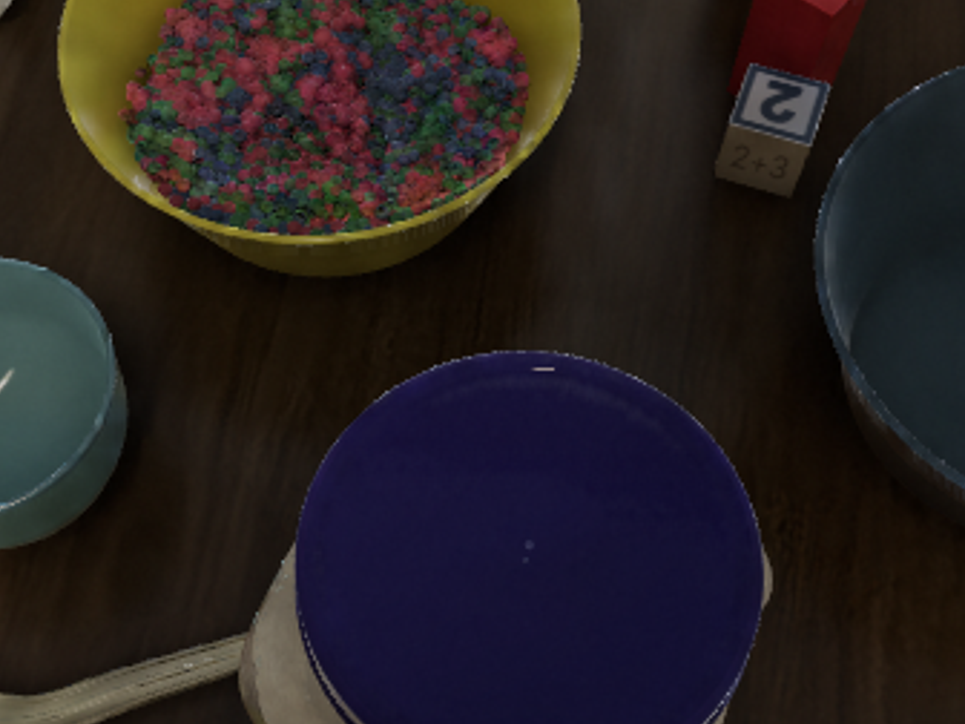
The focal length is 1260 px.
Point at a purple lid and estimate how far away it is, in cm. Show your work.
Location: (495, 469)
Edge pixels: (302, 515), (760, 606)
Span in pixels = √((760 − 302)² + (606 − 515)²) = 467 px
True span ≈ 9.1 cm
Distance = focal length × true span / span in pixels = 1260 × 9.1 / 467 = 24.6 cm
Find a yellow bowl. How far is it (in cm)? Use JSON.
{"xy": [122, 24], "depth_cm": 45.4}
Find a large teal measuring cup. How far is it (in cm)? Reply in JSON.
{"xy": [7, 435], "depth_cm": 43.6}
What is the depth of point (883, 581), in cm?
40.5
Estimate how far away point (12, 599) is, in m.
0.413
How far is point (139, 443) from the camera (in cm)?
43.5
